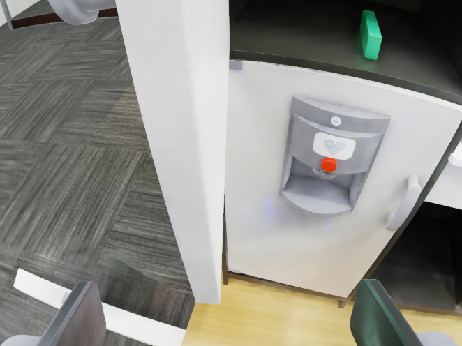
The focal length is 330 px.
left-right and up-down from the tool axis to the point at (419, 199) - 26.6cm right; 5.8cm down.
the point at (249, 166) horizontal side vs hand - Right.
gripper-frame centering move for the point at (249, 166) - 3.2cm right; 3.0cm down.
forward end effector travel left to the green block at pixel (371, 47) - 23.0cm.
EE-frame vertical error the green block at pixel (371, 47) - 12.6cm up.
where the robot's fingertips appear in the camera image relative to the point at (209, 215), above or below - Below.
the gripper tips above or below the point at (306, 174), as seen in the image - Below.
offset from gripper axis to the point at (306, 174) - 11.9cm right; 4.7cm down.
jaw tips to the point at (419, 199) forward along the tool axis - 28.1cm.
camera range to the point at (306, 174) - 47.4cm.
